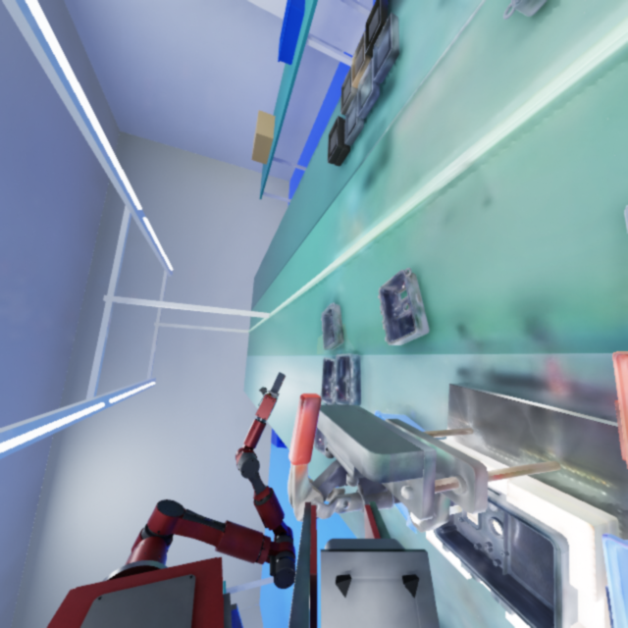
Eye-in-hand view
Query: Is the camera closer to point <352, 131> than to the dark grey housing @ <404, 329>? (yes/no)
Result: No
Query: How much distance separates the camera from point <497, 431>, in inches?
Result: 12.7 in
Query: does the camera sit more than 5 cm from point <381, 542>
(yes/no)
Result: Yes
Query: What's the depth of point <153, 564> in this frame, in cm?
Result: 54.7 cm
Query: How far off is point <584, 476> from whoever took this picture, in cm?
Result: 24.5 cm
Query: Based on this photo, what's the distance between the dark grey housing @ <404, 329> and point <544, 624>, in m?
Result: 0.393 m
